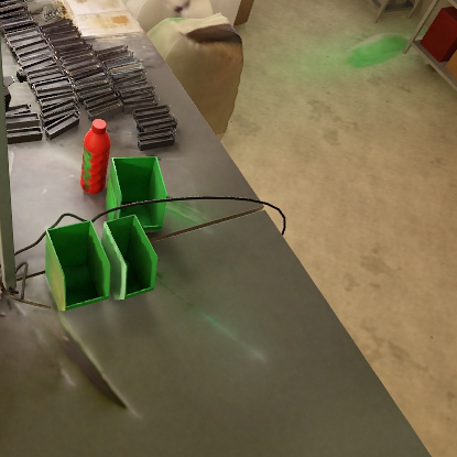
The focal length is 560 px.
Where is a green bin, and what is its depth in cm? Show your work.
Location: (134, 246)
Endpoints: (123, 217), (137, 295)
Size in the image = √((137 − 123)² + (295 − 217)²) = 79 px
Real size ≈ 21.0 cm
Depth = focal length × real size / size in the image = 560 × 21.0 / 79 = 148.9 cm
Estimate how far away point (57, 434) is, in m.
1.33
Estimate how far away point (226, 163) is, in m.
1.95
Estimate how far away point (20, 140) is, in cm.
178.6
